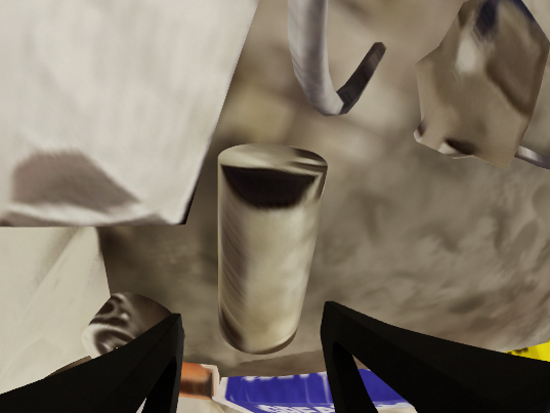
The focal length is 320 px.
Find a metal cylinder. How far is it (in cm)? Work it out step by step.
Position in the image: (266, 278)
Endpoints: (218, 249), (314, 249)
Size in the image = 314 - 218 = 96 px
Actual size ≈ 2.9 cm
Distance from the camera = focal length * actual size / size in the image = 320 * 2.9 / 96 = 9.7 cm
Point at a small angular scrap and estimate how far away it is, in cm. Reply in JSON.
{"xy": [462, 107], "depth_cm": 7.1}
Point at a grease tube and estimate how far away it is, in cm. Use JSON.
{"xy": [237, 390], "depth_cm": 14.7}
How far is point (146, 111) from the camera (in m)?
0.064
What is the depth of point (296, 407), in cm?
13.4
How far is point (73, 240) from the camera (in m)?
0.112
